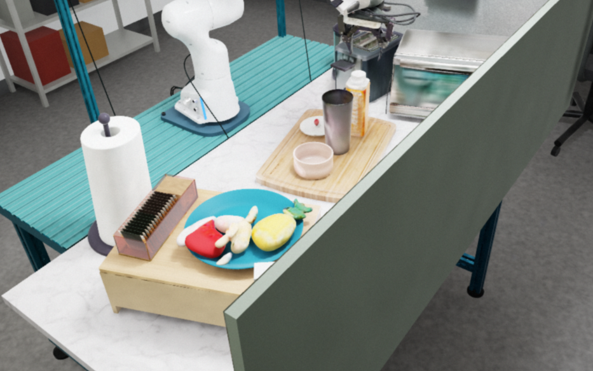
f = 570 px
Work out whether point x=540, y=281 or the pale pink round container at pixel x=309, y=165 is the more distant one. Point x=540, y=281
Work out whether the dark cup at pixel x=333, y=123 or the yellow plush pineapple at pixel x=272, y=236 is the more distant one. The dark cup
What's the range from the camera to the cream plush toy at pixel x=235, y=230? 117 centimeters
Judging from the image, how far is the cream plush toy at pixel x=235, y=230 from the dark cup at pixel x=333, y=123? 54 centimeters
